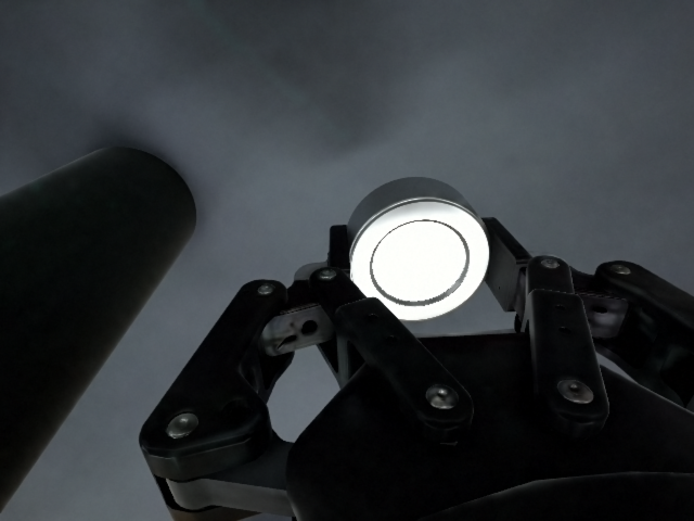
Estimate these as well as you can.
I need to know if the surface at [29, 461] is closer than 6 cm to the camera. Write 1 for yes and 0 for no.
0
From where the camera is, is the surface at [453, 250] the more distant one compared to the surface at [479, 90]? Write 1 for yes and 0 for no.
0
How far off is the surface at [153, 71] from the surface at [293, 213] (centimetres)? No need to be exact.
10 cm
